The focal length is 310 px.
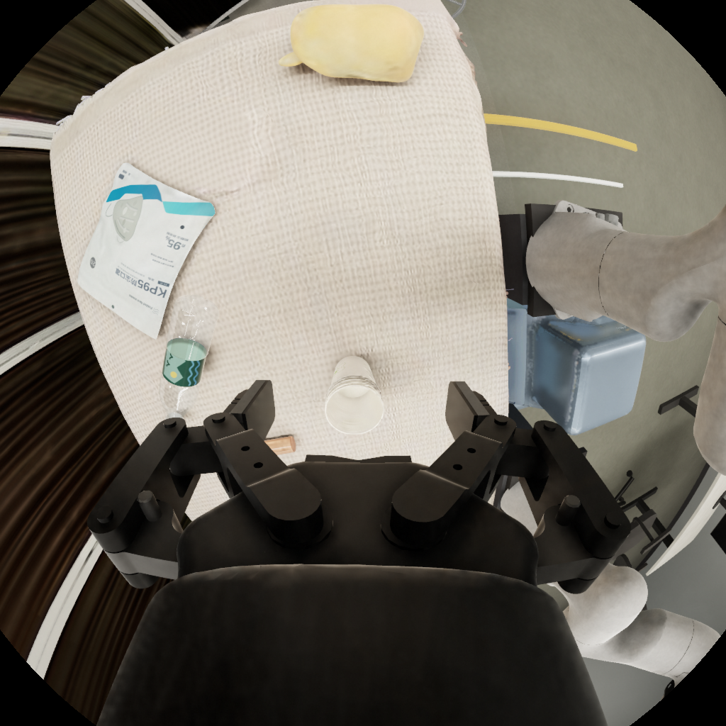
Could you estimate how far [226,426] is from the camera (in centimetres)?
9.8

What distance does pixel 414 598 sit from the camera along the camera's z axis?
0.023 meters

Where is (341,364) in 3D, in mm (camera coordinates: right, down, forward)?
(-30, 1, 428)

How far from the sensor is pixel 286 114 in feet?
1.008

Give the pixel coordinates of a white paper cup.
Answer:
(349, 369)

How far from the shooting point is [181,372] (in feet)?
1.241

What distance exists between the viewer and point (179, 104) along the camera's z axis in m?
0.279

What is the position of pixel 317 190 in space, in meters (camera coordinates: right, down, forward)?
(-0.059, -0.223, 0.356)

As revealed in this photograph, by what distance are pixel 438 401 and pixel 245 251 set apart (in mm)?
369

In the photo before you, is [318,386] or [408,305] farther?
[318,386]

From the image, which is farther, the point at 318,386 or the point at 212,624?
the point at 318,386

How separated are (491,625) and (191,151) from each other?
501 mm

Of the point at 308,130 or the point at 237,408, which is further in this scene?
the point at 308,130

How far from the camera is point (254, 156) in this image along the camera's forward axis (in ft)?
1.080

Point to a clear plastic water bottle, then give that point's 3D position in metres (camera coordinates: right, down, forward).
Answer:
(176,369), at (-0.256, 0.009, 0.374)

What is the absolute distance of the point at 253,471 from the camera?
70 millimetres

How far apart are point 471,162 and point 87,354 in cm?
106.9

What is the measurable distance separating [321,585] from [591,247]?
1.298ft

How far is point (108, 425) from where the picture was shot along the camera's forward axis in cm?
68.7
